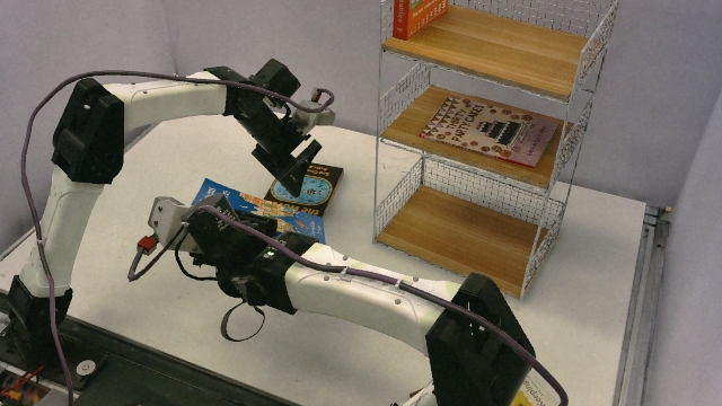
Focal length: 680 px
What distance is the spot at pixel [549, 320] from the camera at? (in meters) Number only.
1.155

What's the distance to the spot at pixel [78, 125] from the camera position? (in meters) Number only.
0.959

How long would a straight line from the spot at pixel [549, 320] to the spot at pixel [633, 26] be? (in meters) Number only.
0.538

What's the distance between the spot at pixel [363, 331] and the spot at pixel [78, 125]? (in meters) Number only.
0.552

What depth does the camera see the spot at pixel [508, 329] at? (in meters) Number only.
0.639

Tell me the distance from the viewpoint to the spot at pixel [47, 307]. (in meters) Number only.
1.017

